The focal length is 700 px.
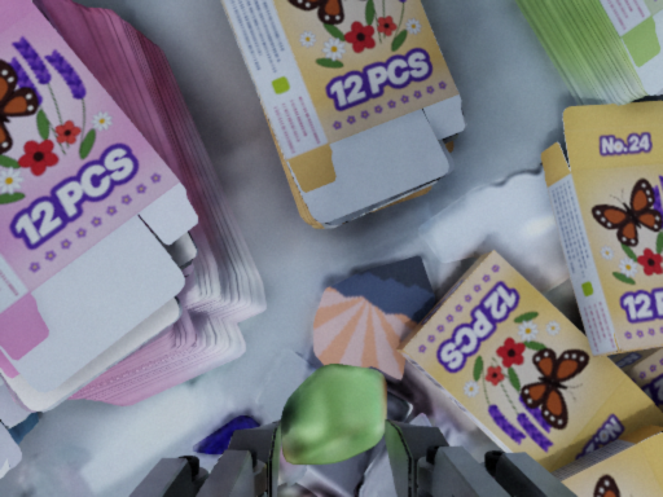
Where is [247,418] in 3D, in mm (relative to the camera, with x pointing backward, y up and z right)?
(-336, -82, -40)

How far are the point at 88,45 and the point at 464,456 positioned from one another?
0.235 metres

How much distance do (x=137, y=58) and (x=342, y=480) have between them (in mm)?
222

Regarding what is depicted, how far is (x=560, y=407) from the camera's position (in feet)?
1.083

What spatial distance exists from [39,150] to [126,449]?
0.151 meters

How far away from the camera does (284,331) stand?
34.0cm

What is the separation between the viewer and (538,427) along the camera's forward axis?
0.328m

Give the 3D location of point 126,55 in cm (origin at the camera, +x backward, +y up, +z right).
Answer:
(-30.4, 8.4, -8.9)

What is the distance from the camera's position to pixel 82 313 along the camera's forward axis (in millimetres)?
246

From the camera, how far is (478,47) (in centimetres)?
35.4

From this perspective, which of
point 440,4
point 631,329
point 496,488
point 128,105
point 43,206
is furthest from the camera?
point 440,4

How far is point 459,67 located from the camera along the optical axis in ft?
1.155

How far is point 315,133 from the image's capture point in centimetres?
30.5

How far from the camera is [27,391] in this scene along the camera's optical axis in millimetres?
250

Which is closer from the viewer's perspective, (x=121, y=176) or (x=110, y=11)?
(x=121, y=176)

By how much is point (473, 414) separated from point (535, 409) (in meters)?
0.030

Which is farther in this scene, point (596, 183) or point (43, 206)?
point (596, 183)
